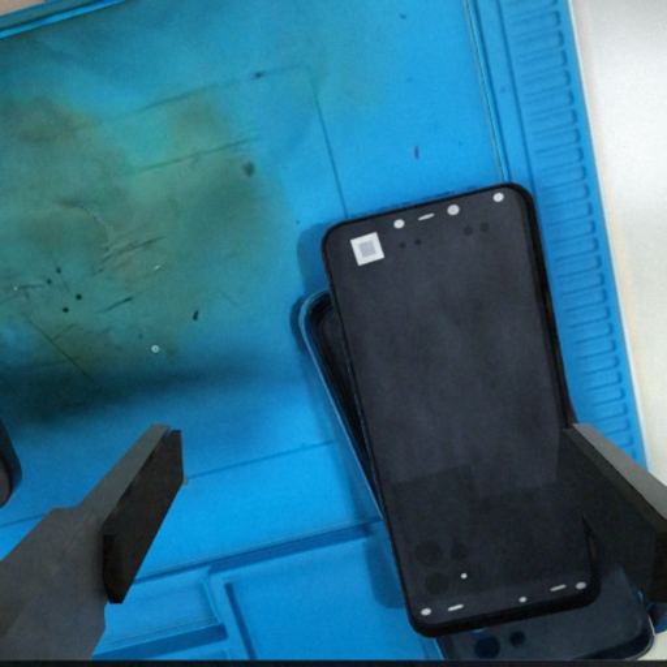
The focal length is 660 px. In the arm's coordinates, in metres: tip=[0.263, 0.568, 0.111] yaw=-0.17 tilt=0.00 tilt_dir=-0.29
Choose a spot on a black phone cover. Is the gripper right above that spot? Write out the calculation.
Black phone cover: at (422, 382)
Spot straight below the gripper: (355, 346)
Offset right in the picture ≈ 0.025 m
Offset up in the picture ≈ -0.013 m
Picture right, in the arm's axes = (cos(yaw), sin(yaw)) = (cos(-0.17), sin(-0.17)) = (0.986, -0.169)
Picture up, in the arm's axes = (-sin(yaw), cos(yaw)) = (0.169, 0.986)
Move = offset right × picture right + offset up × picture up = 0.025 × (0.986, -0.169) + (-0.013) × (0.169, 0.986) = (0.022, -0.017) m
New position = tip + move = (0.263, 0.568) + (0.022, -0.017) = (0.285, 0.551) m
Length of the move = √(0.022² + (-0.017)²) = 0.028 m
Lined up (within 0.02 m)? 0.028 ≥ 0.02, so no
